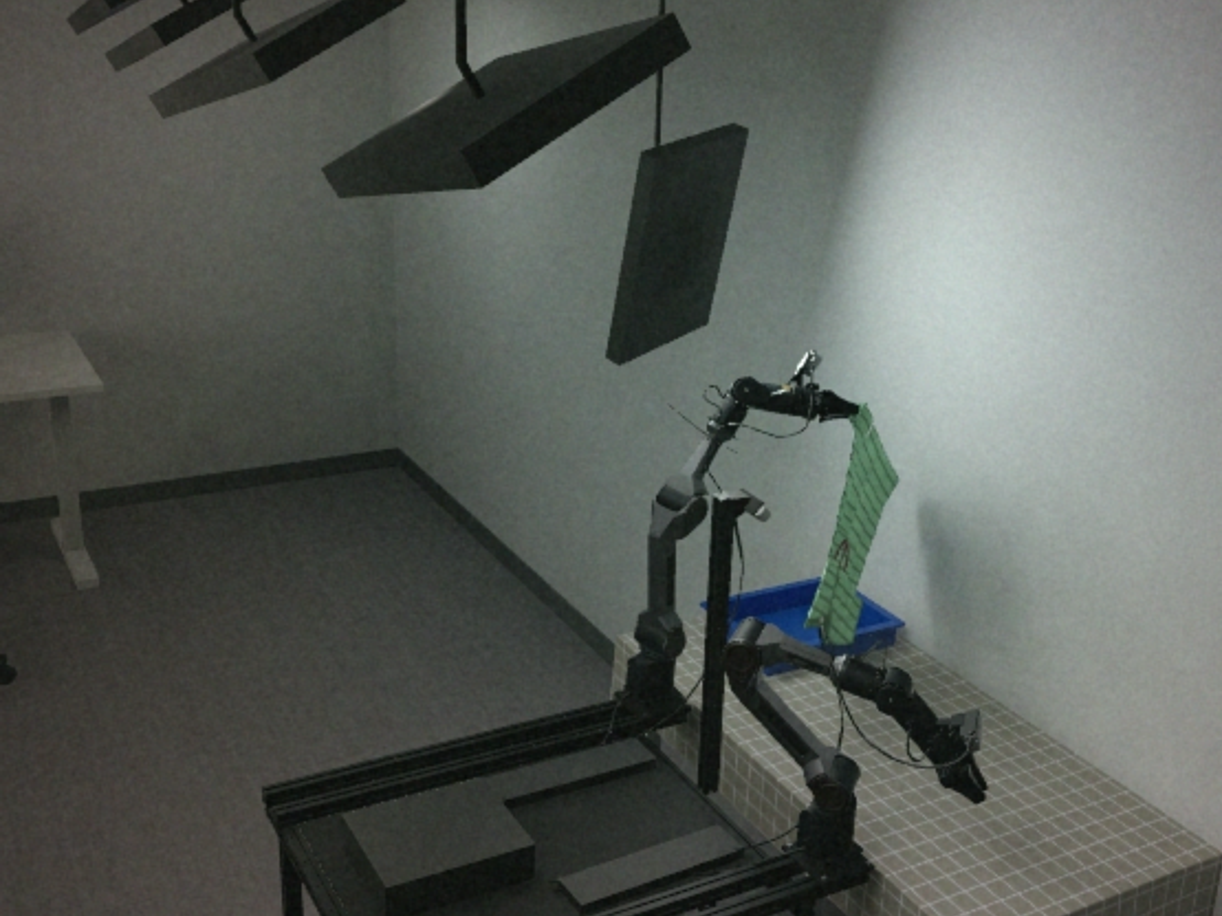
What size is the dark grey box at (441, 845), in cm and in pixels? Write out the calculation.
Physical span ≈ 27.3 cm
Opposite edges: (356, 871), (517, 822)
Span in pixels = sqrt((517 - 356)^2 + (871 - 822)^2) = 168 px
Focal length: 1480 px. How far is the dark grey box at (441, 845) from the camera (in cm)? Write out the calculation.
Distance = focal length * physical span / span in pixels = 1480 * 27.3 / 168 = 240.5 cm
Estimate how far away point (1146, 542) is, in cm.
269.1
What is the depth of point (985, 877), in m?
2.53
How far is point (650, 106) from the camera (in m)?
4.04
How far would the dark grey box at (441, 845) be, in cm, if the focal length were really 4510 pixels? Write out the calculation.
Distance = focal length * physical span / span in pixels = 4510 * 27.3 / 168 = 732.9 cm
